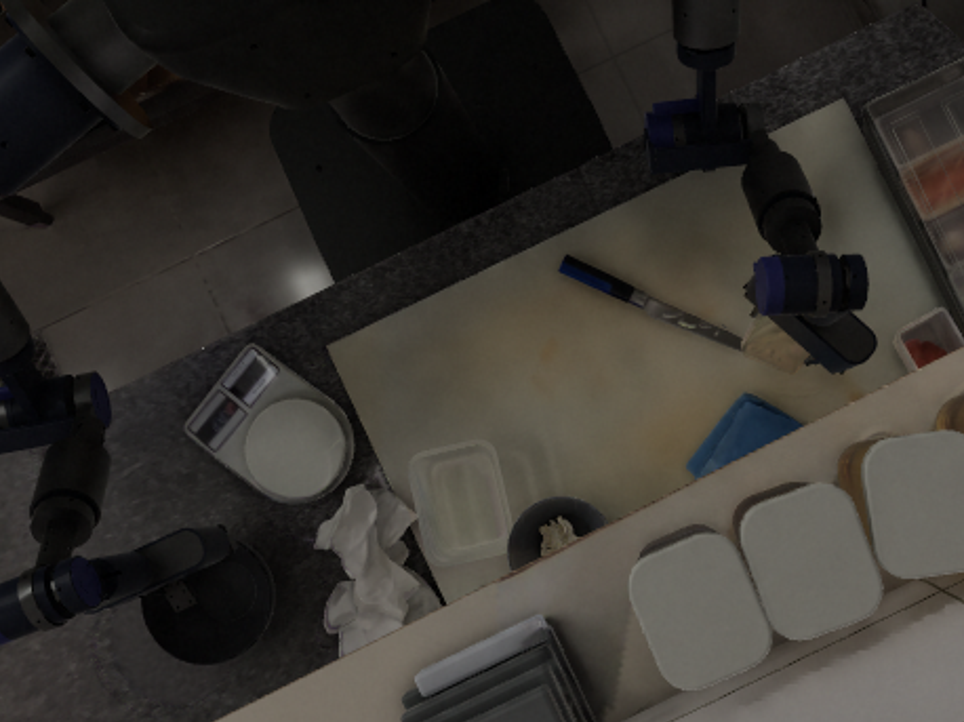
Measured along its longest side, the white kitchen scale is about twenty-two centimetres.
The real-world width of the white kitchen scale is close to sixteen centimetres.
From the viewpoint of this photo, the white kitchen scale is one hundred fifty-six centimetres away.
